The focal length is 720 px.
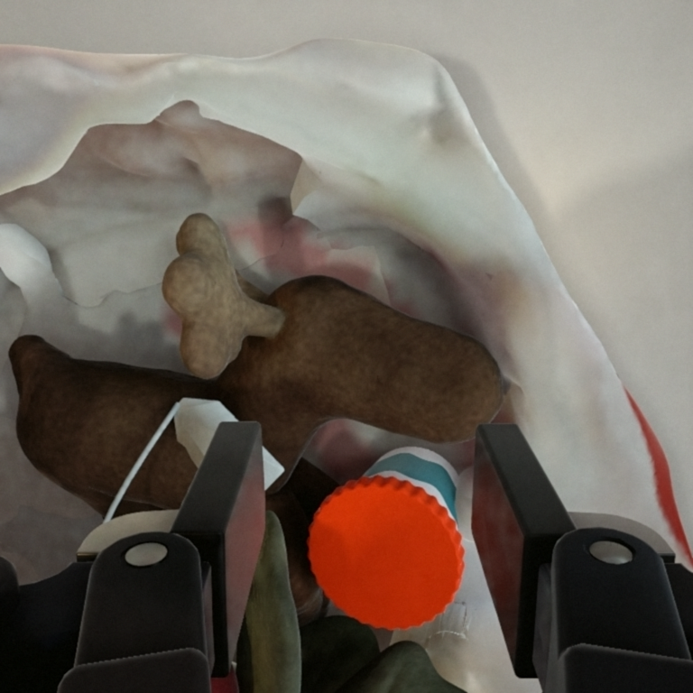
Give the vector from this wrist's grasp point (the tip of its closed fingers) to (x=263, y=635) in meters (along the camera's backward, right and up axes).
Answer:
(-0.081, -0.027, -0.061)

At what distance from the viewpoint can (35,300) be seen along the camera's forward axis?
12.47 inches

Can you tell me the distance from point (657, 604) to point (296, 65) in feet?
0.522

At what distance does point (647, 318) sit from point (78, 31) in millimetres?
243

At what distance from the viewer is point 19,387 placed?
27.8cm

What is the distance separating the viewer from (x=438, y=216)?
21.9 cm

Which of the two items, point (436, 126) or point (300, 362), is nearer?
point (436, 126)

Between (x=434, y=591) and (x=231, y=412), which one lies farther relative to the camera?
(x=231, y=412)

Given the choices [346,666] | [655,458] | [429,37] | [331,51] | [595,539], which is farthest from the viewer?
[346,666]

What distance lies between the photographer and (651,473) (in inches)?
8.91

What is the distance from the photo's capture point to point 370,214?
0.239 m

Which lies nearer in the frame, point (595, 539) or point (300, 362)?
point (595, 539)

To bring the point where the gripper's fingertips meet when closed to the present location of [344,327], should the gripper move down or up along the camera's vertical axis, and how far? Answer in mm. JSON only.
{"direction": "up", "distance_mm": 29}

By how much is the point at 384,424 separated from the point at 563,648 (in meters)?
0.174

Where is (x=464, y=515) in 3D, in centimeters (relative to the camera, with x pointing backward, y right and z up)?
(-24.6, 4.0, -5.8)

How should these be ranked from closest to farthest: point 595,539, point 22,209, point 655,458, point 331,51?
point 595,539 < point 331,51 < point 655,458 < point 22,209

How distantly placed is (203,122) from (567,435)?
0.149 m

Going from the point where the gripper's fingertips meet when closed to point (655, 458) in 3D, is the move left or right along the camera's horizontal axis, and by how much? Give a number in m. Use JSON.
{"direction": "right", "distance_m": 0.094}

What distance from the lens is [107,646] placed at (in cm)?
6.7

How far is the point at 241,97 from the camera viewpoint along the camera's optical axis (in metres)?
0.198

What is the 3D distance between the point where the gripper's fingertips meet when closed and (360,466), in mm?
161

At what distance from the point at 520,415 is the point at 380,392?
0.053 meters

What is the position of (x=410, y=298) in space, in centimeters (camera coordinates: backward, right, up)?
(-26.7, 2.4, 1.8)

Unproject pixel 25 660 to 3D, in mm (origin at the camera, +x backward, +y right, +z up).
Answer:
(-74, -33, -32)

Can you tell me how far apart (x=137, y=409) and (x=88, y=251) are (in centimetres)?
8.8

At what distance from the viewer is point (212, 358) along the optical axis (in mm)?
213

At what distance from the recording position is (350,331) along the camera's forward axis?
0.234 meters
